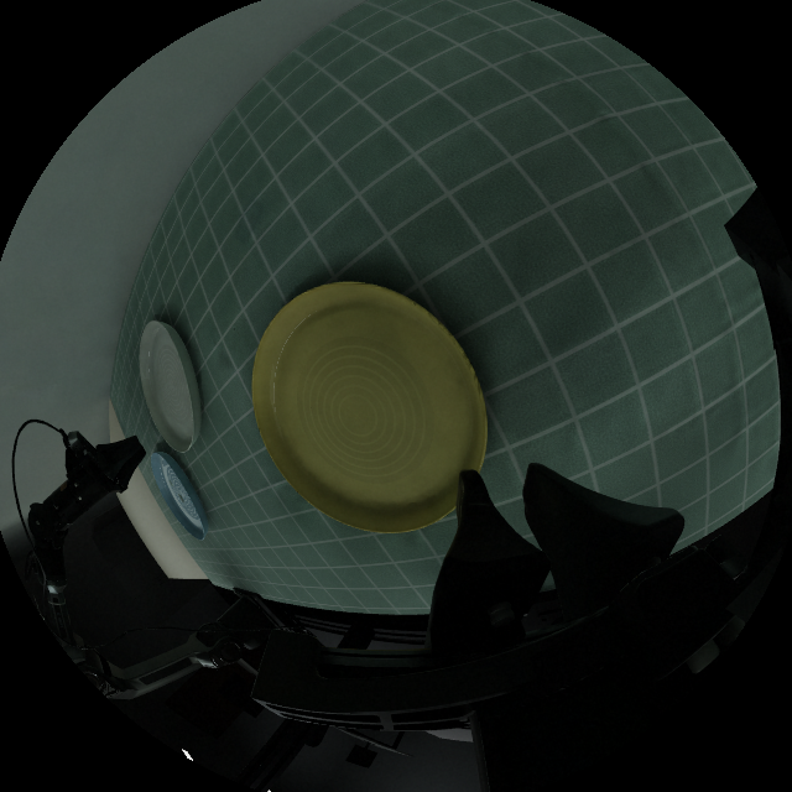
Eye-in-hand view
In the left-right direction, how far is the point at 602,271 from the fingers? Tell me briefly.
Close to 72 mm to the right.
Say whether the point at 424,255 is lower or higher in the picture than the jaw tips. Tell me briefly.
In the picture, the point at 424,255 appears higher than the jaw tips.
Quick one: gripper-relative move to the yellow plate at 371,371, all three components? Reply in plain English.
To get to the yellow plate at 371,371: 60 mm to the left, 31 mm up and 85 mm forward.
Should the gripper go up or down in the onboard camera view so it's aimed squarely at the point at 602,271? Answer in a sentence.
Nudge it up.
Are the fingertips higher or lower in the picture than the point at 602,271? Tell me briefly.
The fingertips are lower in the picture.
